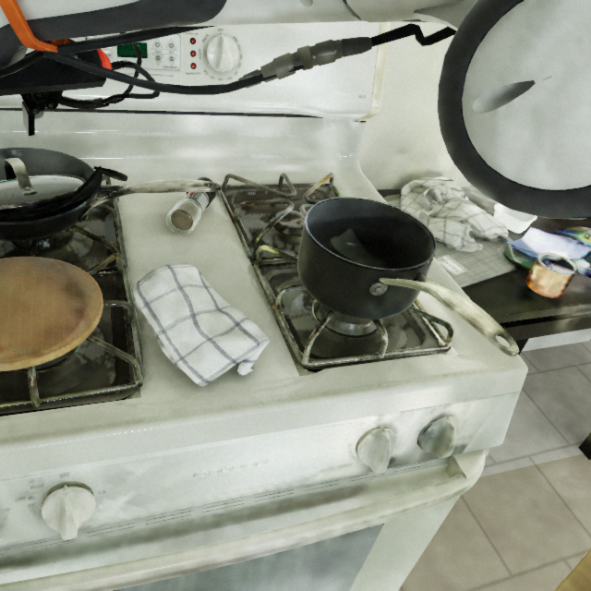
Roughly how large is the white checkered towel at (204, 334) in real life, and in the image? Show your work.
Actual size ~ 16.5 cm
Edges: (144, 276), (245, 373)
Size in the image = sqrt((245 - 144)**2 + (373 - 276)**2) = 140 px
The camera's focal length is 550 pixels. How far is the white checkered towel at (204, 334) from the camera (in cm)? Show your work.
Depth = focal length * actual size / size in the image = 550 * 16.5 / 140 = 64.8 cm
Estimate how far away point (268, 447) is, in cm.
60.1
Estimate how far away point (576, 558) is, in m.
1.490
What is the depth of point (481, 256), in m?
1.205
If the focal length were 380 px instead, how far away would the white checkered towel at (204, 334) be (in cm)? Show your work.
Depth = focal length * actual size / size in the image = 380 * 16.5 / 140 = 44.8 cm
